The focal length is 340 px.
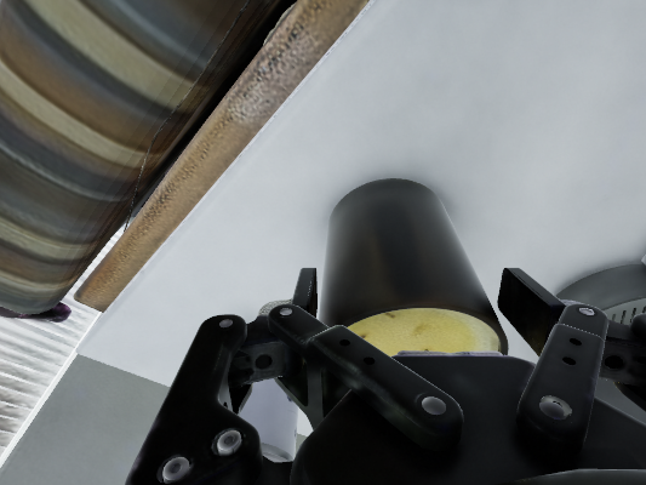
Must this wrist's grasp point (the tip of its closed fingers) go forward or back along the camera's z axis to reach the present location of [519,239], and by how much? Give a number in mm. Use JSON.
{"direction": "forward", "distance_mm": 65}

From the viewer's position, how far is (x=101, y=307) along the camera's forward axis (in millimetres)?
356

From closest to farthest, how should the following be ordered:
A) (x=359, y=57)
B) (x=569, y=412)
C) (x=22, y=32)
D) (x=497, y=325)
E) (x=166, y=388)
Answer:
(x=569, y=412) → (x=497, y=325) → (x=359, y=57) → (x=22, y=32) → (x=166, y=388)

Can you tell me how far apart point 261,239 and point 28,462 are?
64.0cm

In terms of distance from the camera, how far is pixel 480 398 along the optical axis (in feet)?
0.26

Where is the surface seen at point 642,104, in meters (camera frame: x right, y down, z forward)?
(0.171, -0.073, 0.171)

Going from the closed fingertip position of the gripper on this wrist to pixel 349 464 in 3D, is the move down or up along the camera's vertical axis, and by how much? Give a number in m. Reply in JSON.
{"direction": "down", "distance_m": 0.027}

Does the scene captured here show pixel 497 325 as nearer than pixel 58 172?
Yes

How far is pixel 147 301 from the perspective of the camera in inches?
11.63

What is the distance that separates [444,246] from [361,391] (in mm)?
100

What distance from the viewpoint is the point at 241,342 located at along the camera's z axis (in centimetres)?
10.4

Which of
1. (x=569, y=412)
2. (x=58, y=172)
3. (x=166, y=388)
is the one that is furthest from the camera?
(x=166, y=388)

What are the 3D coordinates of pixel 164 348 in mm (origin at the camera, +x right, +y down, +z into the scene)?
(-157, 106, 343)

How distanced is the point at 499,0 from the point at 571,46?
0.144 feet

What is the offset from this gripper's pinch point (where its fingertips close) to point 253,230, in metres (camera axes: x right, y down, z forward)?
(-0.089, -0.024, 0.071)

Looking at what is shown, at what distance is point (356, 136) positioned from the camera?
0.626ft

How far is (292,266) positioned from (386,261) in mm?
123

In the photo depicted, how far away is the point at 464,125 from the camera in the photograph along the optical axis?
0.18 metres

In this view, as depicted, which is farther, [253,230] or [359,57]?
[253,230]

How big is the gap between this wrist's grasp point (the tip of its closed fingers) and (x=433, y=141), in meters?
0.08

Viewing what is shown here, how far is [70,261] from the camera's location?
0.34 meters

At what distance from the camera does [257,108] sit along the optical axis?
219mm

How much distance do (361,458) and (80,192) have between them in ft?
1.01

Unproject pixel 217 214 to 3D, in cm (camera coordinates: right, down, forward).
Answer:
(-7.0, -1.9, 23.1)

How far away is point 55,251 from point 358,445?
0.36m

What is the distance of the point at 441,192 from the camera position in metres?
0.21

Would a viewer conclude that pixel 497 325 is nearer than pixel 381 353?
No
